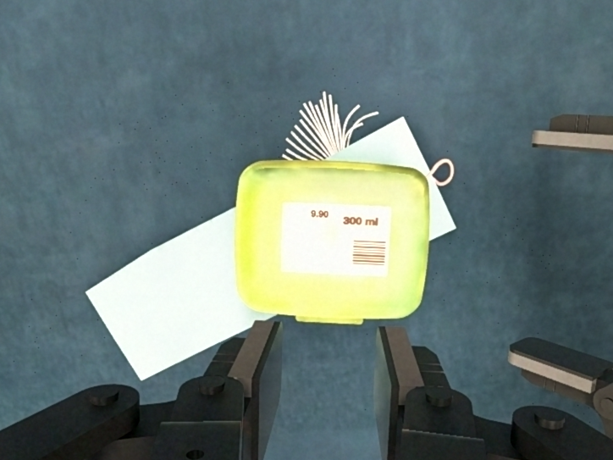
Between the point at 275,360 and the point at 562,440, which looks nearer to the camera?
the point at 562,440

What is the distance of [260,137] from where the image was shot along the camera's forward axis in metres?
0.341

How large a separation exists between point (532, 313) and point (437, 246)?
0.223ft

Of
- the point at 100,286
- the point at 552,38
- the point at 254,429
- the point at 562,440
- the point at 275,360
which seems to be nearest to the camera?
the point at 562,440

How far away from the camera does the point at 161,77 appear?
33.8 centimetres

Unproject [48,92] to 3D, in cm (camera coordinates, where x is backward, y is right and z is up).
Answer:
(-34.3, -14.5, 7.7)

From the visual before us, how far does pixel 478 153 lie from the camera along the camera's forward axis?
1.101 feet

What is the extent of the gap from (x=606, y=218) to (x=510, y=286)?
6.5 centimetres

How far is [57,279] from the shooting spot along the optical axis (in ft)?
1.190

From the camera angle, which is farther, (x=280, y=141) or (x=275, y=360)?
(x=280, y=141)

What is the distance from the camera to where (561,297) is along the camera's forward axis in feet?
1.140

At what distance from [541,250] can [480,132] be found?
0.250 ft

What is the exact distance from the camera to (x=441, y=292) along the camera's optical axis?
1.151 ft

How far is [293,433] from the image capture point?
1.220ft

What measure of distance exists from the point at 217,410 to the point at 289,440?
284mm

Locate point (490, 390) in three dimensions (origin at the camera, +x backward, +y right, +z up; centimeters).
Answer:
(-36.0, 11.0, -9.6)

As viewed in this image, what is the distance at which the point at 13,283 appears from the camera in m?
0.365

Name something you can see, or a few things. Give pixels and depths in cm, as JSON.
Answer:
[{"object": "green box", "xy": [355, 233], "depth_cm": 27.4}]
